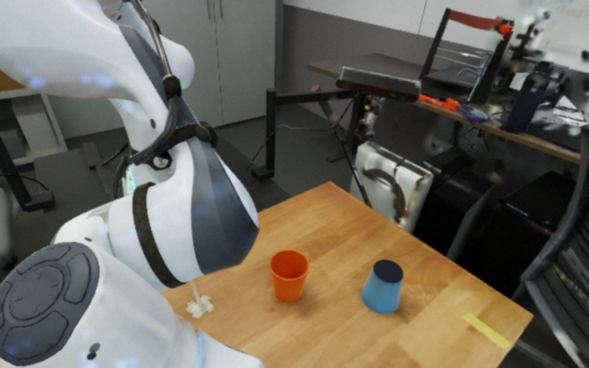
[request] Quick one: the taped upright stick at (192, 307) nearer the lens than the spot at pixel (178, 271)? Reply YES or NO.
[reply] NO
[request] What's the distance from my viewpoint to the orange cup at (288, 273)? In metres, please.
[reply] 0.702m, roughly.
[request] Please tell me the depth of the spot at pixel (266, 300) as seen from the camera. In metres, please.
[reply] Depth: 0.670m.
